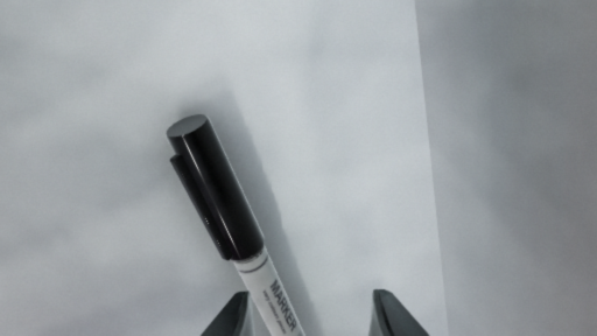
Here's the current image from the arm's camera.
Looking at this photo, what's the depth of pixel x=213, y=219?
117 millimetres.
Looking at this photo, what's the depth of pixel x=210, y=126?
107 millimetres.
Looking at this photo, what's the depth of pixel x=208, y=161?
108 millimetres.
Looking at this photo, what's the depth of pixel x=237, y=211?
117 millimetres.
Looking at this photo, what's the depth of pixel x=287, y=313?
143 millimetres.
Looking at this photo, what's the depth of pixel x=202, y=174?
109 millimetres.
